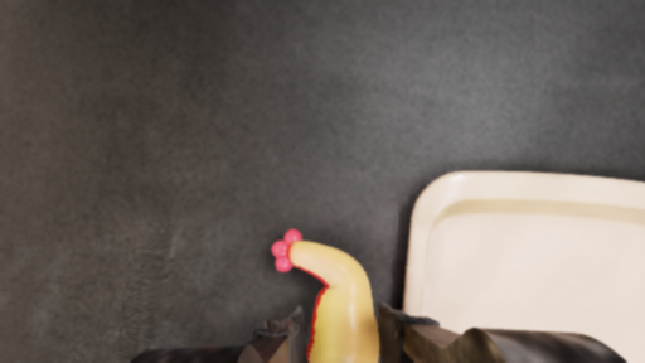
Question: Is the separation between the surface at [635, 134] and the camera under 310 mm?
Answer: yes

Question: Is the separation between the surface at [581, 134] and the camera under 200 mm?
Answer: yes

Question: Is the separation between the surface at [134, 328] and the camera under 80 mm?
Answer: no

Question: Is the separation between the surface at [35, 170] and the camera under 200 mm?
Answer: yes

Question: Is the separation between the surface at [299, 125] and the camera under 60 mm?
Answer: no

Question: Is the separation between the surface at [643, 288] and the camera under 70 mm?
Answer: no

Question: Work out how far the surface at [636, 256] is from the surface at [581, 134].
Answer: 61 mm

